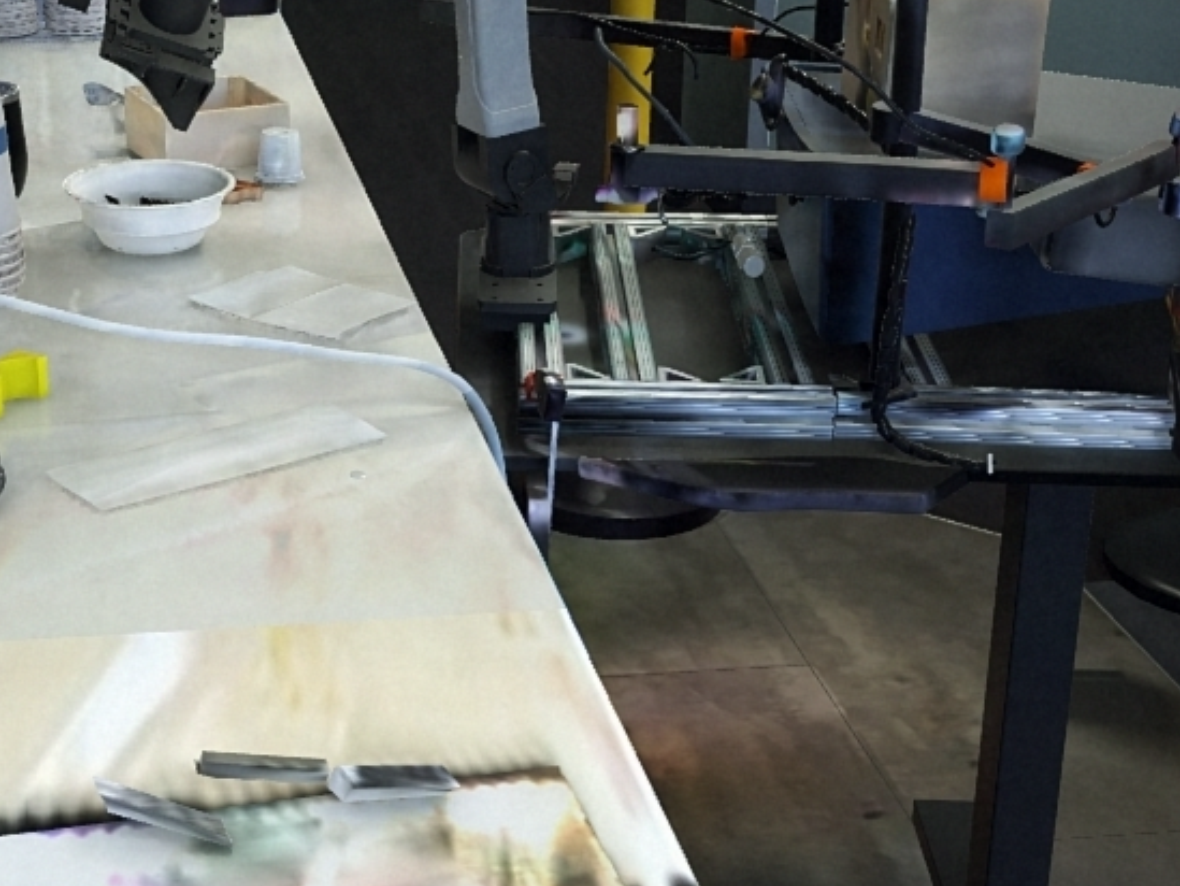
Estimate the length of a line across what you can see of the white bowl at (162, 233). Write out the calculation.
Physical span ≈ 12.3 cm
Edge pixels: (80, 206), (218, 206)
Span in pixels = 218 - 80 = 138 px
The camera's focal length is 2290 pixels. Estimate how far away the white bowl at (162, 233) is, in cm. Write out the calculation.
Distance from the camera = focal length · physical span / span in pixels = 2290 · 12.3 / 138 = 204.1 cm
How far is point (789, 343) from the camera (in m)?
1.99
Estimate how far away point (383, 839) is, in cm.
114.4
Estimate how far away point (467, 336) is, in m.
2.12
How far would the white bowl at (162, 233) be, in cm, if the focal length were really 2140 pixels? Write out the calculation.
Distance from the camera = focal length · physical span / span in pixels = 2140 · 12.3 / 138 = 190.7 cm
